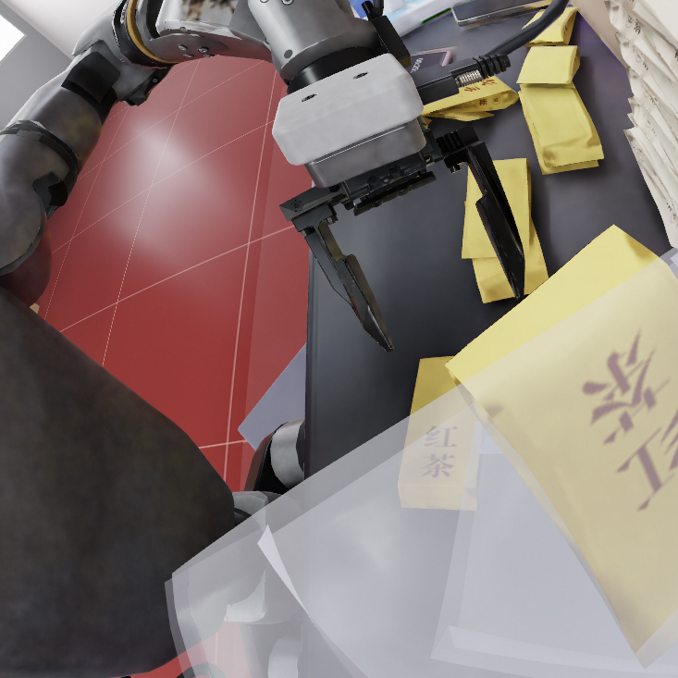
the yellow sachet at <547, 104> vs the clear plastic box at <460, 593>, which is further away yellow sachet
the spot at pixel <176, 469> vs the spot at pixel <228, 216>, which is further away spot at pixel <228, 216>
the spot at pixel <546, 128> vs the spot at pixel <161, 397>, which is further away spot at pixel <161, 397>
the spot at pixel <429, 311> vs the spot at pixel <242, 448>, which is further away spot at pixel <242, 448>
